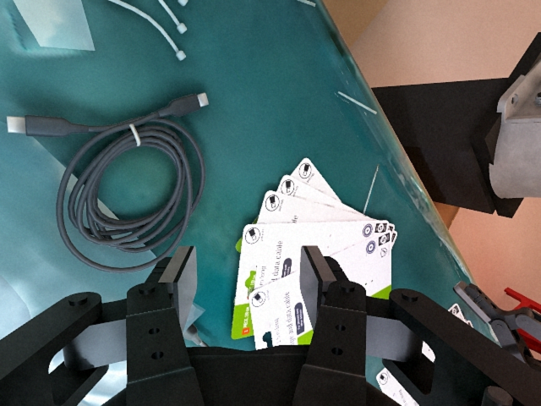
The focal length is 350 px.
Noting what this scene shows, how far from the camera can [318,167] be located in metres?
0.315

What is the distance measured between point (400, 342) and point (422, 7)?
1.647m

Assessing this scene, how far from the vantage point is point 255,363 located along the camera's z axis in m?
0.080

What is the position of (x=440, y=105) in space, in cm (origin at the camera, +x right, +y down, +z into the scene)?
(26.3, -15.1, 53.9)

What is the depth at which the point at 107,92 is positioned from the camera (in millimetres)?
210

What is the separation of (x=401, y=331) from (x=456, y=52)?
1849mm

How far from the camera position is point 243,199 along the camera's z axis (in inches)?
10.97

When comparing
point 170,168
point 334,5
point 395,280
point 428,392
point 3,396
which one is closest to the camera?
point 3,396

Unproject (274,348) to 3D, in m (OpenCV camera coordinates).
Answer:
(0.001, 0.036, 0.087)

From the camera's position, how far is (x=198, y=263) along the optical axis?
26.8cm

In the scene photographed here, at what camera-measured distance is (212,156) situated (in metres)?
0.256

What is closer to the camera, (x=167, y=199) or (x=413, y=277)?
(x=167, y=199)

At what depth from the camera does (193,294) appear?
5.89 inches

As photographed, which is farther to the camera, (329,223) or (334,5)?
(334,5)

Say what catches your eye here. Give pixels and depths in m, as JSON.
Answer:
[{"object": "coiled dark grey cable", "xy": [157, 138], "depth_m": 0.220}, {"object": "loose white tie", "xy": [183, 56], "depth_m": 0.224}, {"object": "fanned card", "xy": [259, 244], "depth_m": 0.285}]

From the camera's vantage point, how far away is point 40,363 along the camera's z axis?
8.2 centimetres

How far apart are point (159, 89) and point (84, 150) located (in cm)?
6.2

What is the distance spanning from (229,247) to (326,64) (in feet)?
0.570
